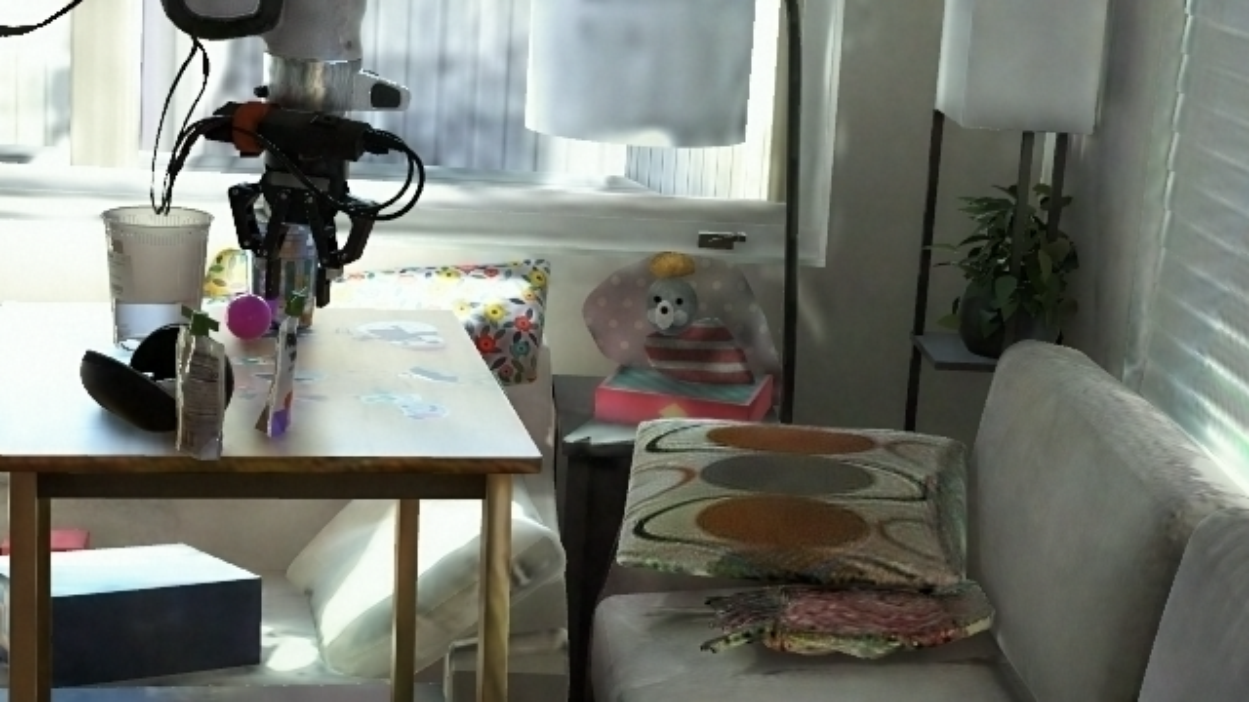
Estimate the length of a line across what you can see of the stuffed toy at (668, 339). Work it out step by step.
True size ≈ 11.7 cm
Endpoints: (646, 352), (709, 317)
Apparent size = √((709 − 646)² + (352 − 317)²) = 72 px
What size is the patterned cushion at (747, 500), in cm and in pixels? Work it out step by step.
True size ≈ 49.1 cm
Endpoints: (626, 493), (965, 514)
Apparent size = √((965 − 626)² + (514 − 493)²) = 340 px
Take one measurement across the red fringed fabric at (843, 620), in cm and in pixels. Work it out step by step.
True size ≈ 39.0 cm
Endpoints: (708, 624), (993, 617)
Apparent size = √((993 − 708)² + (624 − 617)²) = 285 px
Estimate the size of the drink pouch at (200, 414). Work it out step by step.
True size ≈ 11.0 cm
Endpoints: (200, 335), (200, 459)
Apparent size = 459 − 335 = 124 px
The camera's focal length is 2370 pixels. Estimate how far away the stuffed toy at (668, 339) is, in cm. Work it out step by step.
Distance = focal length × true size ÷ apparent size = 2370 × 11.7 ÷ 72 = 385.1 cm
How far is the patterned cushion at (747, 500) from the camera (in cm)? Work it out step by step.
Distance = focal length × true size ÷ apparent size = 2370 × 49.1 ÷ 340 = 342.3 cm
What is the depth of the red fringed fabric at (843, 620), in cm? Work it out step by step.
Distance = focal length × true size ÷ apparent size = 2370 × 39.0 ÷ 285 = 324.3 cm
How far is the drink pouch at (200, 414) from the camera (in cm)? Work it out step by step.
Distance = focal length × true size ÷ apparent size = 2370 × 11.0 ÷ 124 = 210.2 cm
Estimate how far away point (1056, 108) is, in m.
3.783
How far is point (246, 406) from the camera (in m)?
2.263
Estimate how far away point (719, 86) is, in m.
3.661
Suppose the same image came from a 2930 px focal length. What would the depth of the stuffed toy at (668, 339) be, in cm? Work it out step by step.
Distance = focal length × true size ÷ apparent size = 2930 × 11.7 ÷ 72 = 476.1 cm
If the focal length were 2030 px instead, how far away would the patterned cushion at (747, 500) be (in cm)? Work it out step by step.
Distance = focal length × true size ÷ apparent size = 2030 × 49.1 ÷ 340 = 293.2 cm
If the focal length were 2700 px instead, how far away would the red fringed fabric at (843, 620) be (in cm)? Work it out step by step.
Distance = focal length × true size ÷ apparent size = 2700 × 39.0 ÷ 285 = 369.5 cm
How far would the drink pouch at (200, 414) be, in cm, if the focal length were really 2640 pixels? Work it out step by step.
Distance = focal length × true size ÷ apparent size = 2640 × 11.0 ÷ 124 = 234.2 cm
